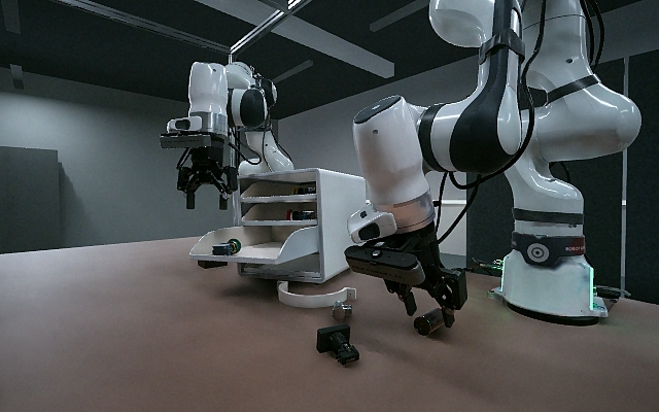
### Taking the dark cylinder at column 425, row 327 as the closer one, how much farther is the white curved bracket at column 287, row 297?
approx. 15.8 cm

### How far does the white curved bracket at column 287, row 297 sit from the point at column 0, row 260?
approx. 128.7 cm

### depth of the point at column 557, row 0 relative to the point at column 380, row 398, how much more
approx. 18.6 cm

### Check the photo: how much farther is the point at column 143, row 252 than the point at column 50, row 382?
approx. 93.8 cm

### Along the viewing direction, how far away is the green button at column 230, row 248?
approx. 75.3 cm

